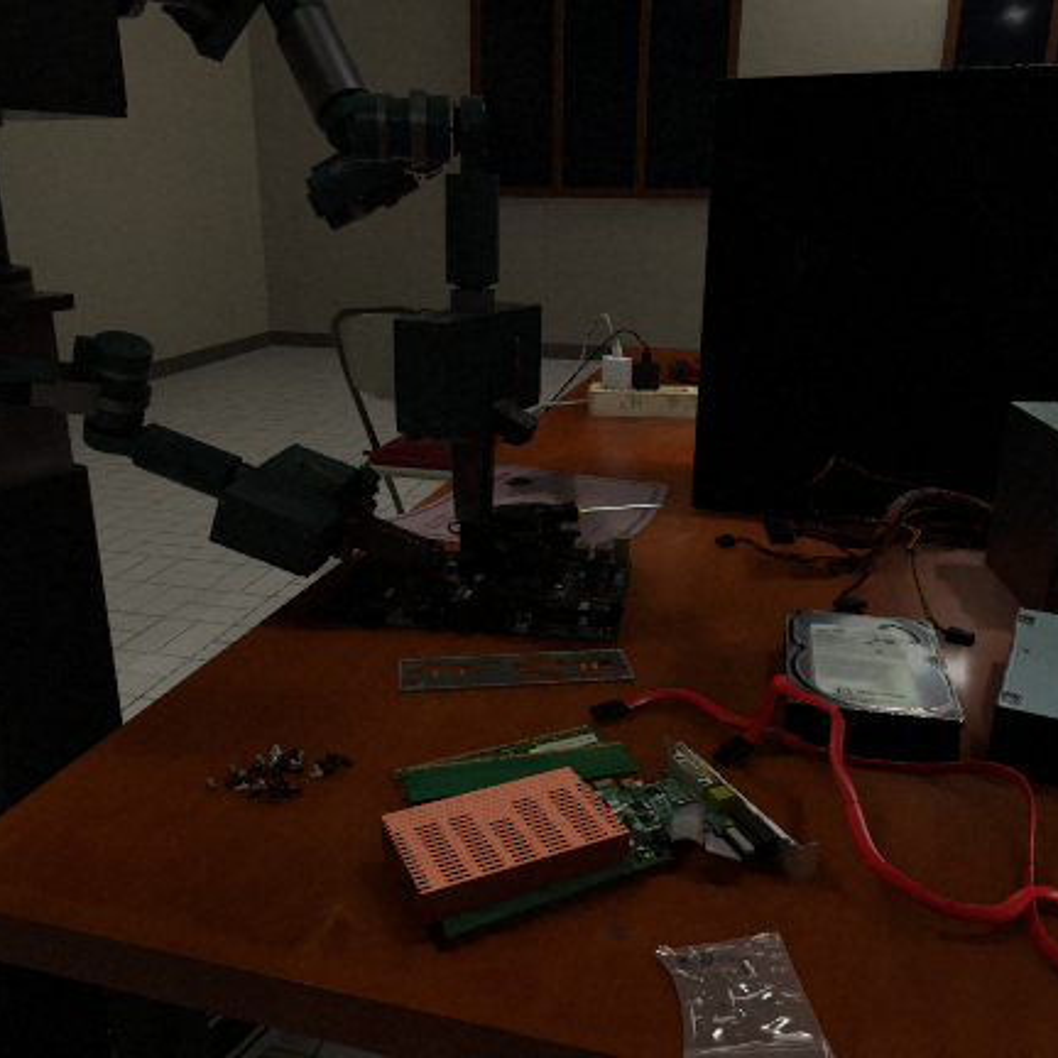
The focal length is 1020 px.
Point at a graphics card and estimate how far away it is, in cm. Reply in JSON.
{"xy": [488, 858], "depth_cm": 47.6}
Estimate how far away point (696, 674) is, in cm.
71.3
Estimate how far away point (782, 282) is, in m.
0.967
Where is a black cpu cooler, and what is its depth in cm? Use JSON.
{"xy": [488, 544], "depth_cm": 81.4}
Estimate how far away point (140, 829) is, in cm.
53.8
